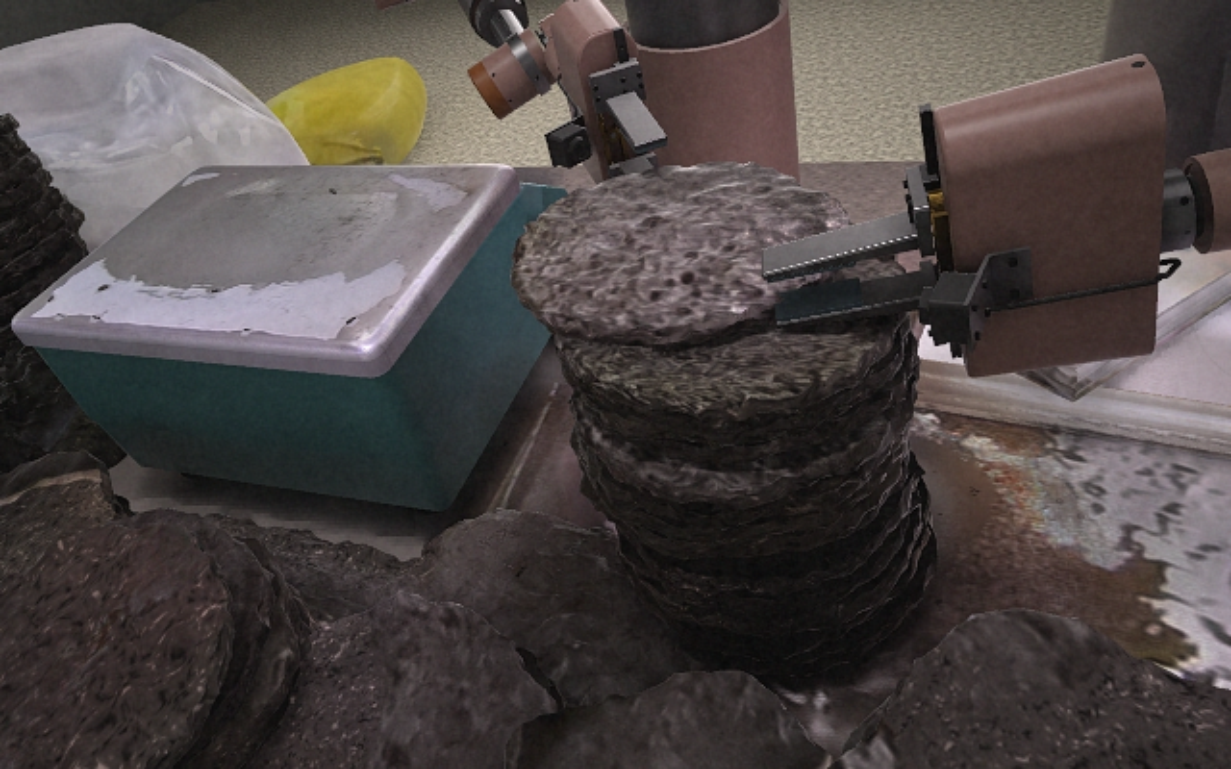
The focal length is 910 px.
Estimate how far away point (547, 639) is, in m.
0.578
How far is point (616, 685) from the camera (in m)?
0.549
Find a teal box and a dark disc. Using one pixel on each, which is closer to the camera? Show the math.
Teal box: at (395, 383), depth ≈ 59.4 cm
Dark disc: at (689, 275), depth ≈ 50.2 cm
Compare the depths: 50.2 < 59.4
Closer: dark disc
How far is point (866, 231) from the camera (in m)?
0.435
